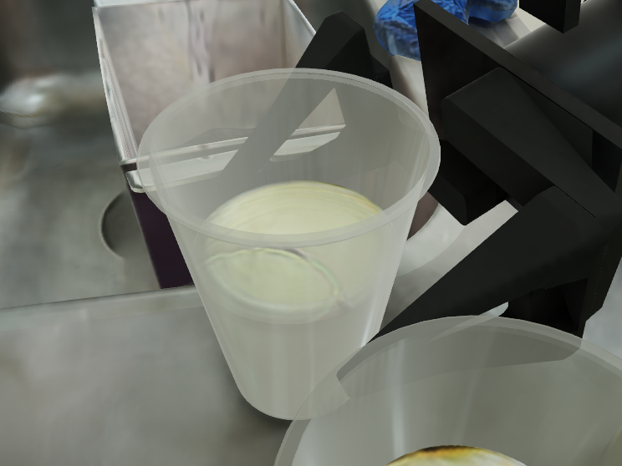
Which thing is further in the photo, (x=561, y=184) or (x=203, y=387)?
(x=203, y=387)

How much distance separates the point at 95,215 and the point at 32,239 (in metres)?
0.05

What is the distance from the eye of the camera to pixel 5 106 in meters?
0.58

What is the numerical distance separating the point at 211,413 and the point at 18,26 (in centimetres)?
48.8

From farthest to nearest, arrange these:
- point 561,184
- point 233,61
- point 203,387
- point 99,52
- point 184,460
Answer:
point 233,61, point 99,52, point 203,387, point 184,460, point 561,184

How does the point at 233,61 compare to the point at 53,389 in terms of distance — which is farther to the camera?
the point at 233,61

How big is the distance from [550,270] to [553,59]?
0.264ft

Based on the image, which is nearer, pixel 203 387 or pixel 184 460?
pixel 184 460

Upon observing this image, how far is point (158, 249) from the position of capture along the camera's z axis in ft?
1.09

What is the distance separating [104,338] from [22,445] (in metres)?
0.05

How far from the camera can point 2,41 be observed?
22.58 inches

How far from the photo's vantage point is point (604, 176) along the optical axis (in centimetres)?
16.5

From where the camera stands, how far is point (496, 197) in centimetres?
22.9

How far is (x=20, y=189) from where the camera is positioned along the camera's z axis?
527mm

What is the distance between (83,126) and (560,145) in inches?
20.61

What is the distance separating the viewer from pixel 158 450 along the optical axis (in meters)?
0.21

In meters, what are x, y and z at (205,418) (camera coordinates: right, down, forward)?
(-0.038, 0.069, 0.222)

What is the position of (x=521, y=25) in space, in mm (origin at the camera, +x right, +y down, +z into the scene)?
(159, -157, 435)

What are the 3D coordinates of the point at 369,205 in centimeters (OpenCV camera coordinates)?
(2.1, -0.9, 20.4)

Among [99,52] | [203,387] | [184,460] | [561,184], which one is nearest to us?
[561,184]

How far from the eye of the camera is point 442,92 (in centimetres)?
23.3

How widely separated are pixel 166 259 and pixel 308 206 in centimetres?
16.0

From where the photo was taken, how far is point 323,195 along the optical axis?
0.21 m
